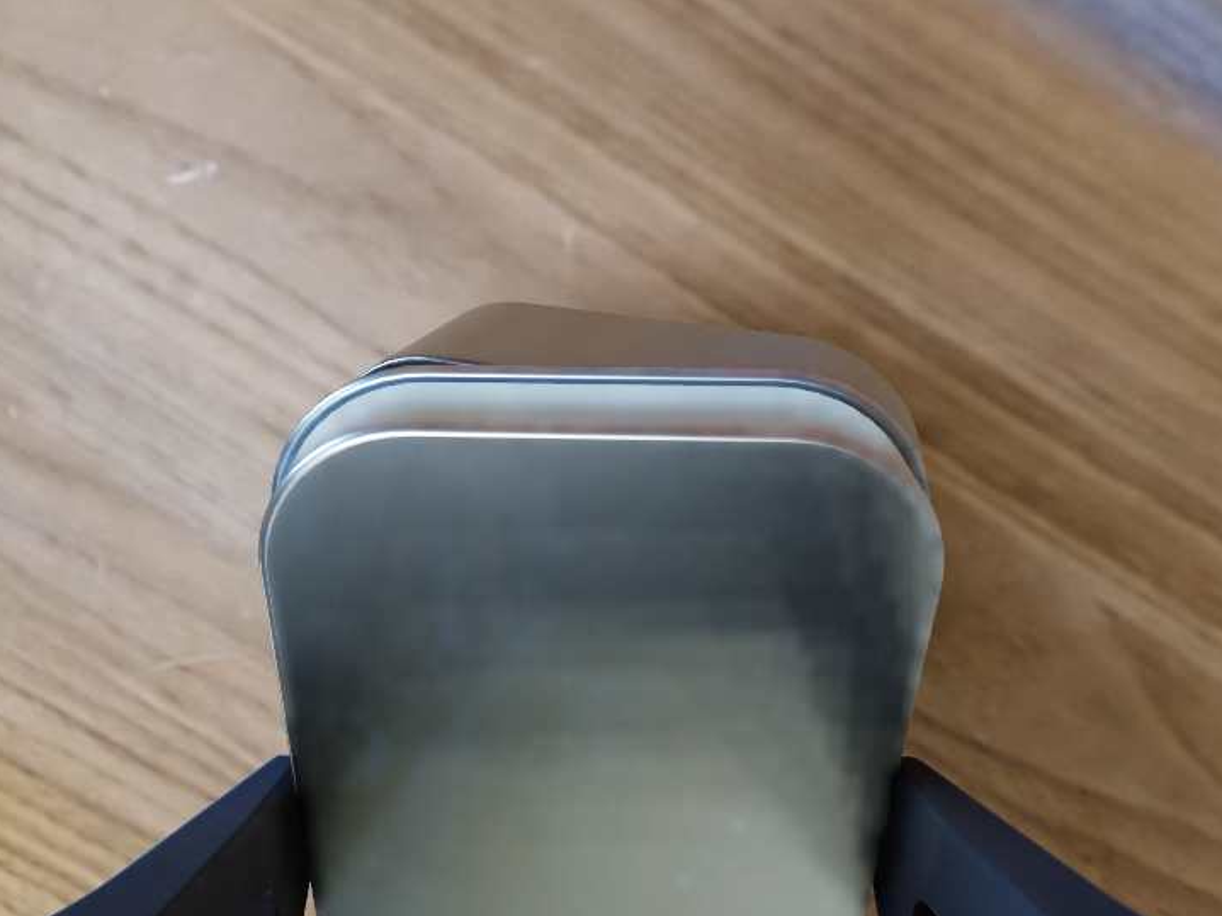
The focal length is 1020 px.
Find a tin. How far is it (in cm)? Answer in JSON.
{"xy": [622, 575], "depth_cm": 8.9}
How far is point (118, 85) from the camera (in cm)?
17.7
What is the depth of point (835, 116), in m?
0.170
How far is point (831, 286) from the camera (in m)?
0.175
